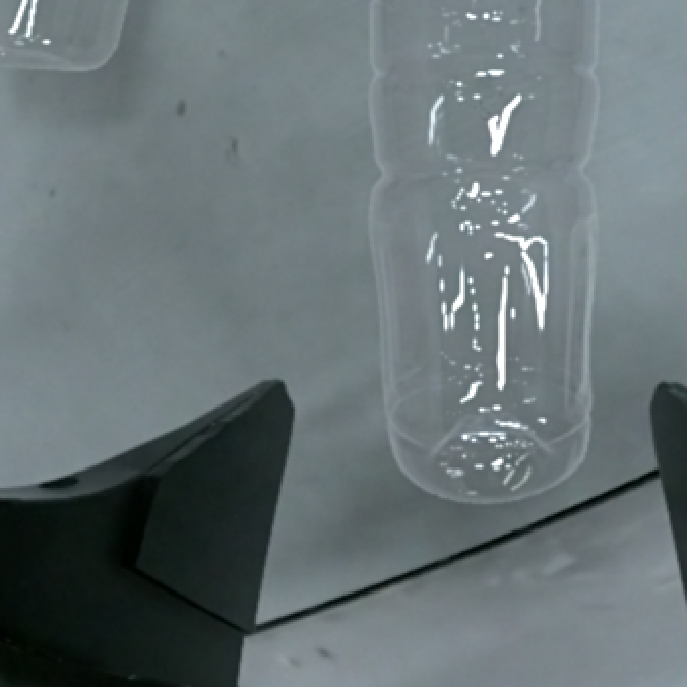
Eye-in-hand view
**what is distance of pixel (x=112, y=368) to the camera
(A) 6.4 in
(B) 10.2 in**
B

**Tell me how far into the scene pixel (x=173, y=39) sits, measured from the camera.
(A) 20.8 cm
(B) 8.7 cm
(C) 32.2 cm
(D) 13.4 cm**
A

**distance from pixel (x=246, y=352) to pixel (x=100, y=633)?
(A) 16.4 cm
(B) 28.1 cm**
A

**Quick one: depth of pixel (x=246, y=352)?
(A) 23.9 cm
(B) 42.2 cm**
A

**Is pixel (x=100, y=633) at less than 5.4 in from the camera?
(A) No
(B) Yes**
B

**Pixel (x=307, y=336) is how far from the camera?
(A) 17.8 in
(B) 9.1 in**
B

